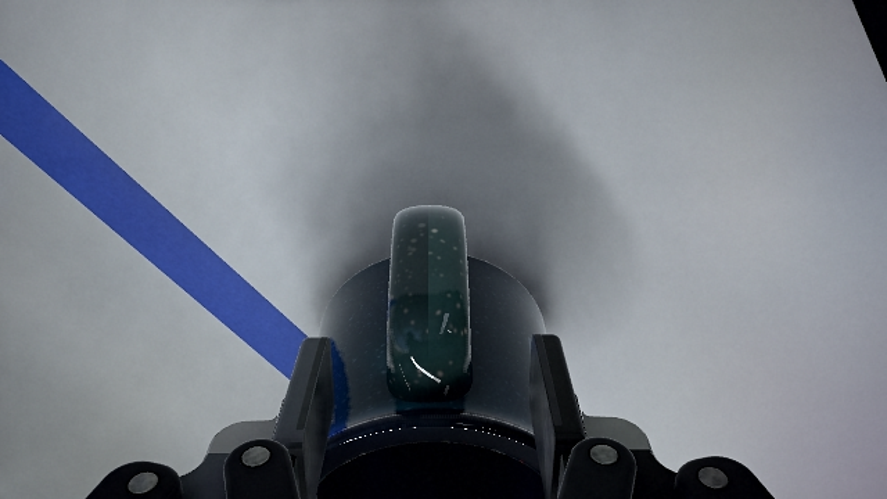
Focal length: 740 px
The gap between the jaw tips and the point at (855,89) is about 7.2in.
The gap between the jaw tips and the point at (746,42) is about 6.1in.
The gap between the jaw tips and the point at (840,13) is about 7.0in.
